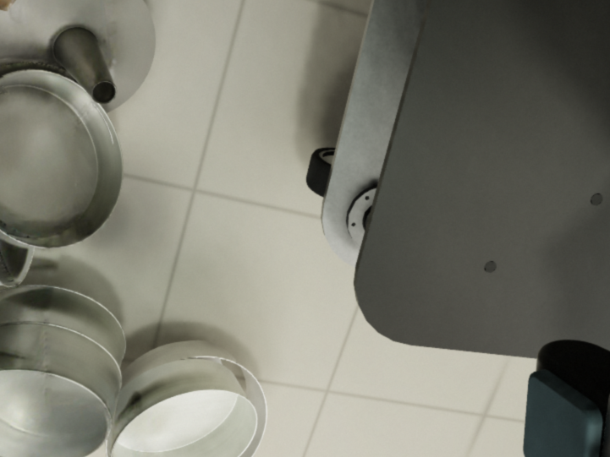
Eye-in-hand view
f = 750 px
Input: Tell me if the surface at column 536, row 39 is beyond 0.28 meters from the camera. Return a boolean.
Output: true
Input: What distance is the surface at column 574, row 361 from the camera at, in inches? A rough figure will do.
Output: Looks like 6 inches.
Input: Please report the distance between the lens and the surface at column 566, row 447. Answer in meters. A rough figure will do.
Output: The surface at column 566, row 447 sits about 0.14 meters away.
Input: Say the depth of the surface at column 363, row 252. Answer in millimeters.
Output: The camera is 730 millimeters from the surface at column 363, row 252.
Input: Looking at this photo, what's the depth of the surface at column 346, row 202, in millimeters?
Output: The surface at column 346, row 202 sits about 897 millimeters away.
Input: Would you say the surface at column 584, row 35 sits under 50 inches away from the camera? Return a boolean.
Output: true
